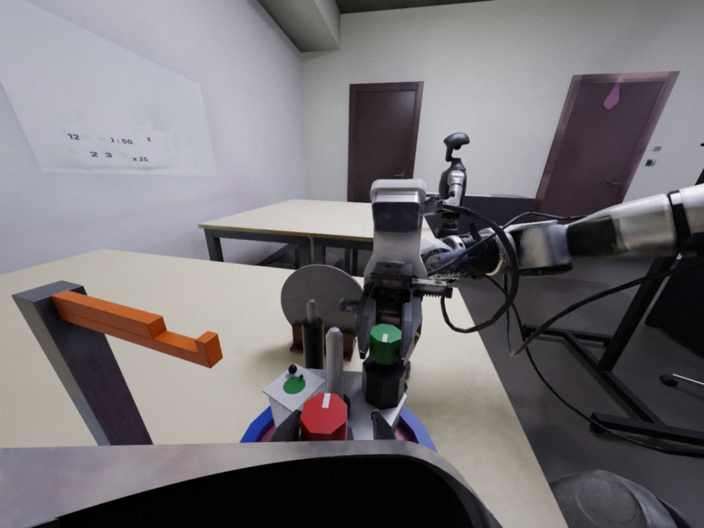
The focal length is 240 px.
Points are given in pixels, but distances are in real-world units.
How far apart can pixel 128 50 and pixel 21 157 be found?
0.763m

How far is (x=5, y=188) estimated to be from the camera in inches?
34.41

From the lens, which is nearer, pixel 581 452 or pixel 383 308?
pixel 383 308

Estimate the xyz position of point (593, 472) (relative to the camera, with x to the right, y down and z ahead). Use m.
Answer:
(0.346, 0.298, 0.337)

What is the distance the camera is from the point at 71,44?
100.6 centimetres

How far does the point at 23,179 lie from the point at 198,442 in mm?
1385

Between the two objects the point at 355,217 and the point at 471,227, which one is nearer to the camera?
the point at 471,227

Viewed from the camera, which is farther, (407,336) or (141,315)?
(407,336)

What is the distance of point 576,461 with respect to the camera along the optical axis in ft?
3.087

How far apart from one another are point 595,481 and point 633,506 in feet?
0.126

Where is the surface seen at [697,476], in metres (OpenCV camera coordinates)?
(1.324, 0.814, 0.903)

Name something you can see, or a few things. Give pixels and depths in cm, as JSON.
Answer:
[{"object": "metal stand", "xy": [45, 310], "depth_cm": 8.8}]

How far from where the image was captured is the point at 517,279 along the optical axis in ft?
0.647

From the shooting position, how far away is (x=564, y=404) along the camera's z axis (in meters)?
1.172

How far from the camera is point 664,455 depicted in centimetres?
97.0

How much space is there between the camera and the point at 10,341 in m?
0.398

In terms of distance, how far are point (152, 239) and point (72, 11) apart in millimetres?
1018

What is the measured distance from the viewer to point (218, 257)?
1.305 meters
